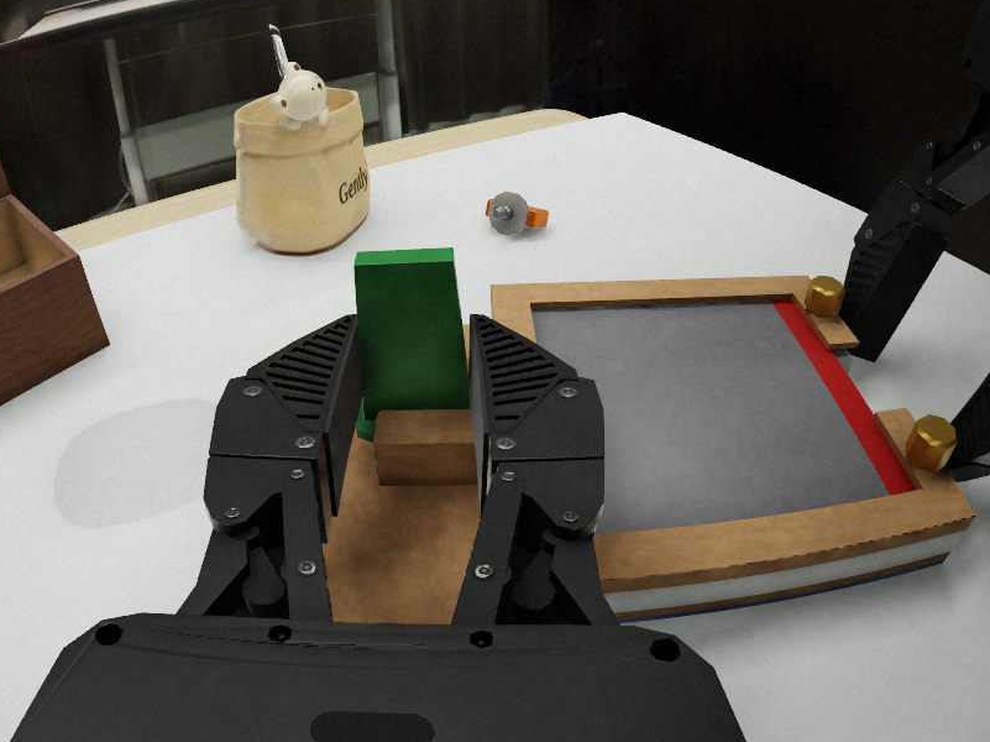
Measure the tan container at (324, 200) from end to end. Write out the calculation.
Physical size ≈ 10.3 cm
Opposite edges: (298, 64), (304, 255)
Size in pixels = √((304 − 298)² + (255 − 64)²) = 191 px
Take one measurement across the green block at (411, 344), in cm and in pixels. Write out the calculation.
Physical size ≈ 3.2 cm
Opposite edges: (359, 347), (464, 342)
Size in pixels = √((464 − 359)² + (347 − 342)²) = 105 px
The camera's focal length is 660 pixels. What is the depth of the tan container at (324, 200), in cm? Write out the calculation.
Distance from the camera = focal length × physical size / size in pixels = 660 × 10.3 / 191 = 35.6 cm
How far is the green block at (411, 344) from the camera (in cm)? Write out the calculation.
Distance from the camera = focal length × physical size / size in pixels = 660 × 3.2 / 105 = 20.1 cm
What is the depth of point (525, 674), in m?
0.065
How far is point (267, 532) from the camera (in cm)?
11.9
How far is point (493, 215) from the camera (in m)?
0.352
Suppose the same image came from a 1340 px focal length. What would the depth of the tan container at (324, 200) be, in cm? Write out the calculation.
Distance from the camera = focal length × physical size / size in pixels = 1340 × 10.3 / 191 = 72.3 cm
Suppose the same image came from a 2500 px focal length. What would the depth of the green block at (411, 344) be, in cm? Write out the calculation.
Distance from the camera = focal length × physical size / size in pixels = 2500 × 3.2 / 105 = 76.2 cm
